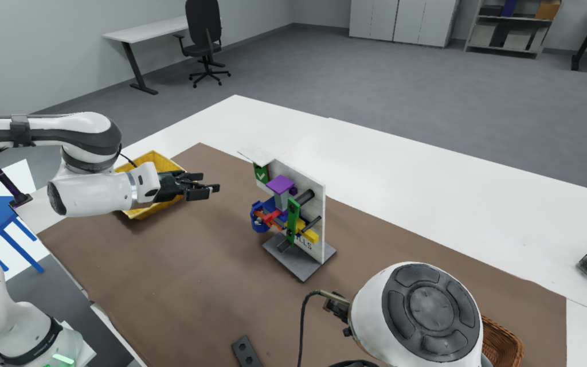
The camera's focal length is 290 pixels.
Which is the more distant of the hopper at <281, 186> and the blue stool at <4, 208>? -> blue stool
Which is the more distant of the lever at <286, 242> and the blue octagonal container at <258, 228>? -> blue octagonal container
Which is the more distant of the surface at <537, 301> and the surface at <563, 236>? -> surface at <563, 236>
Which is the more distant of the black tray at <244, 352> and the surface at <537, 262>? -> surface at <537, 262>
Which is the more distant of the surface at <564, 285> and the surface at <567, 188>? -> surface at <567, 188>
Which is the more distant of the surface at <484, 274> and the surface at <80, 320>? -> surface at <80, 320>
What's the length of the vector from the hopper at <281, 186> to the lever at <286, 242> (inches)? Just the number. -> 7.1
